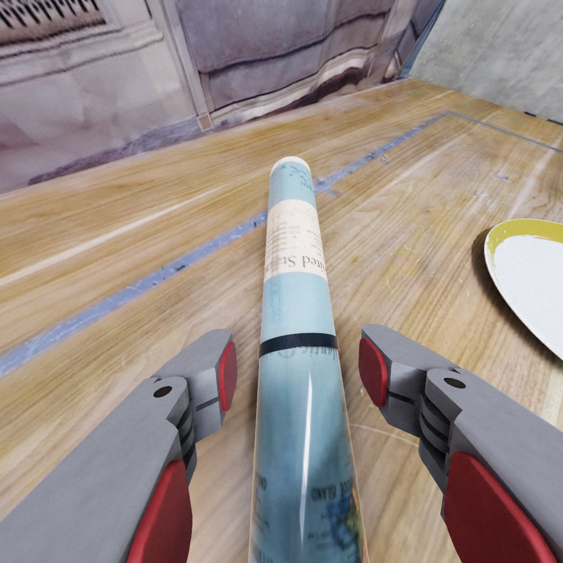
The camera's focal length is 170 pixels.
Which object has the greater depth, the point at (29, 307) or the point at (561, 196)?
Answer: the point at (561, 196)
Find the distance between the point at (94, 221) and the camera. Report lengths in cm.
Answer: 23.4 cm
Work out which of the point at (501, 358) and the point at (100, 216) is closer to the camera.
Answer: the point at (501, 358)
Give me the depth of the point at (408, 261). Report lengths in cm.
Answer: 23.1 cm
